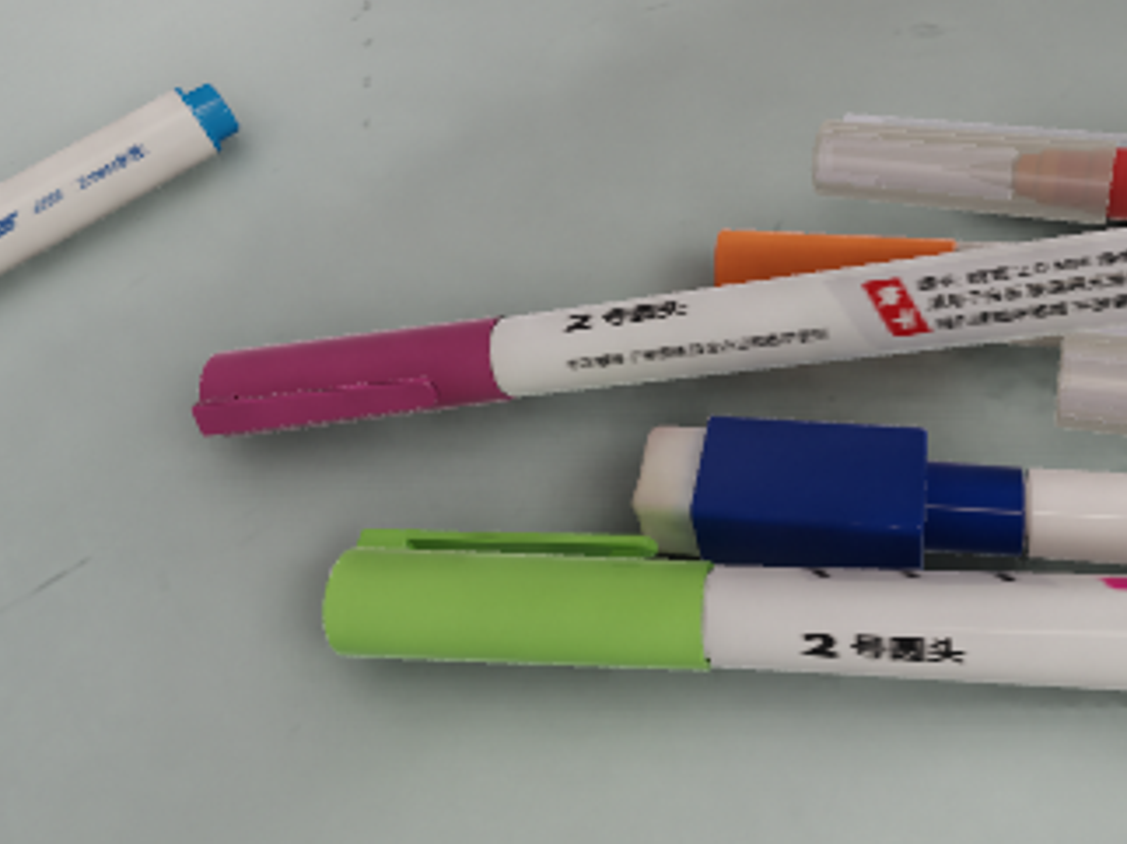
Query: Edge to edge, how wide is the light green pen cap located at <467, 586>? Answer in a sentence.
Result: That'd be about 0.014m.
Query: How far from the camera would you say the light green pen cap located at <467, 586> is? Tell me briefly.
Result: 0.114m or so.
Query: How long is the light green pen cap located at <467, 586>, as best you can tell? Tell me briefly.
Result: Probably 0.040m.
